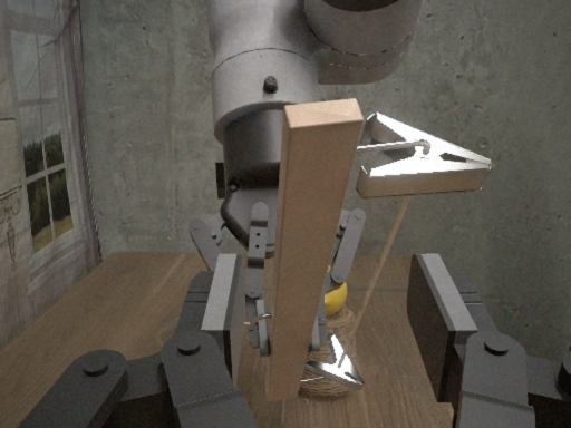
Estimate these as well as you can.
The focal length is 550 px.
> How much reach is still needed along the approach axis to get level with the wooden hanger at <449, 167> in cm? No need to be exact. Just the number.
8
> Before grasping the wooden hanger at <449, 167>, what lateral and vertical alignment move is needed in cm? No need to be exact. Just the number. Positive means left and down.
-6, -1
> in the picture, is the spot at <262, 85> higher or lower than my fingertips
higher
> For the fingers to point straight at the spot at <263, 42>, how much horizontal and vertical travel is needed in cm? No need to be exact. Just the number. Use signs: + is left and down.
3, -2
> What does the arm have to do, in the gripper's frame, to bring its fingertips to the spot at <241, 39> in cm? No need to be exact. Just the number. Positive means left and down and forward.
5, -2, 31
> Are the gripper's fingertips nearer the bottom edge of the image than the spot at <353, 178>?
yes
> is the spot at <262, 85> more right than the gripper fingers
no
